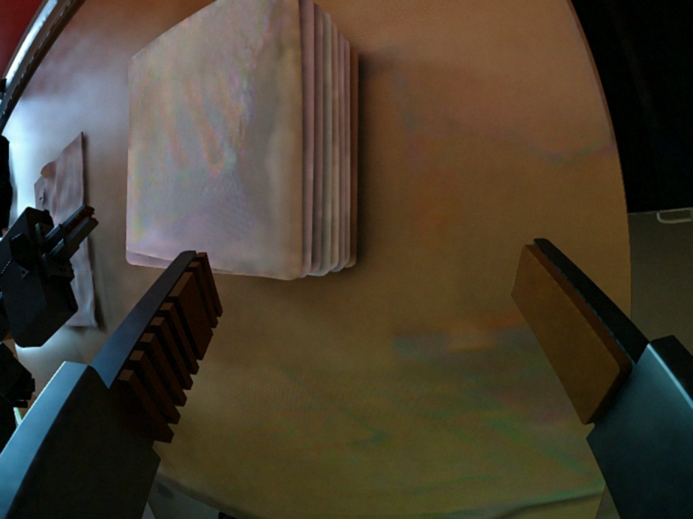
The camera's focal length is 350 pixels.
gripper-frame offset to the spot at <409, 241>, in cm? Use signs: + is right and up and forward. (+3.8, -6.5, +14.5)
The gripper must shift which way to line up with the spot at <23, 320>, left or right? left
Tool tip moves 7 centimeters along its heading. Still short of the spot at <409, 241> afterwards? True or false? True
